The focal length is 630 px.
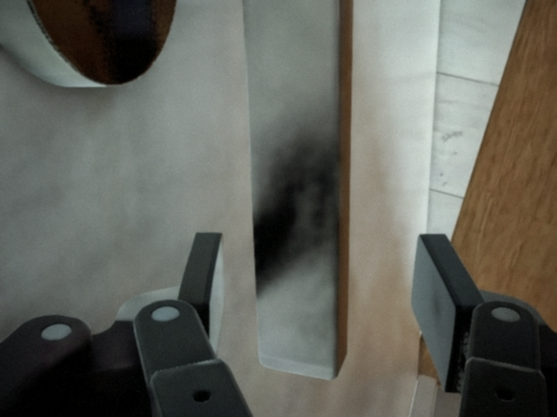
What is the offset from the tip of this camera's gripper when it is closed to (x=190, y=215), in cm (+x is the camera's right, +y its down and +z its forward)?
(-4.2, -1.2, 5.0)

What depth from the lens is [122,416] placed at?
0.115m

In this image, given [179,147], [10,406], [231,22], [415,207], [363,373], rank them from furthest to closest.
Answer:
[415,207]
[363,373]
[231,22]
[179,147]
[10,406]

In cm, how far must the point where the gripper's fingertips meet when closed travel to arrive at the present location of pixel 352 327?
37.2

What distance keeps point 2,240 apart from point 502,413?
0.103 metres

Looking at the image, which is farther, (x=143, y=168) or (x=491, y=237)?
(x=491, y=237)

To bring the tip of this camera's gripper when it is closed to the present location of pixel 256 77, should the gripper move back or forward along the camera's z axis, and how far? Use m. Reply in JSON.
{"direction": "back", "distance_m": 0.031}

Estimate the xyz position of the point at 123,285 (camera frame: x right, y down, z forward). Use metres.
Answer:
(-0.045, 0.022, 0.180)

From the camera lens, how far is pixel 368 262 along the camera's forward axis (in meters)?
0.571

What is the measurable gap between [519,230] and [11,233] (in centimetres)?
105.4

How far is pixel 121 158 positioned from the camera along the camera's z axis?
173 mm

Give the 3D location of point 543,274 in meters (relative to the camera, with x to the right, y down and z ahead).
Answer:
(0.461, 0.116, 1.089)

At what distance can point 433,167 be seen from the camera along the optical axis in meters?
1.088

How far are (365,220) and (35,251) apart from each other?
0.417 meters

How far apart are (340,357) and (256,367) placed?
145mm

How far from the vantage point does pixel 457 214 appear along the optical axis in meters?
1.103

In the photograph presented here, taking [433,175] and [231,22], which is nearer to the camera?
[231,22]

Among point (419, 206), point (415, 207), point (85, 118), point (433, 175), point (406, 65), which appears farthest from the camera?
point (433, 175)

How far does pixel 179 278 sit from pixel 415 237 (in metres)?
0.772

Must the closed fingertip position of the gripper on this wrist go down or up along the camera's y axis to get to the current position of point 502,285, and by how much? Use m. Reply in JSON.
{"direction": "down", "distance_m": 0.123}

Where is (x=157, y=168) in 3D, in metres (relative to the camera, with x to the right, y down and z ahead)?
(-0.037, -0.012, 0.193)

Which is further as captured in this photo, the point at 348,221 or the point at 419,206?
the point at 419,206

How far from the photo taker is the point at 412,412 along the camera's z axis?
1.131 meters

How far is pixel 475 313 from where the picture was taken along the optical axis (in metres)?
0.120

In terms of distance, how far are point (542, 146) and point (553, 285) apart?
251 millimetres

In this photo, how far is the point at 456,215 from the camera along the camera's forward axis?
1.104 meters

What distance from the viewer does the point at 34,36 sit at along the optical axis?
0.124 metres
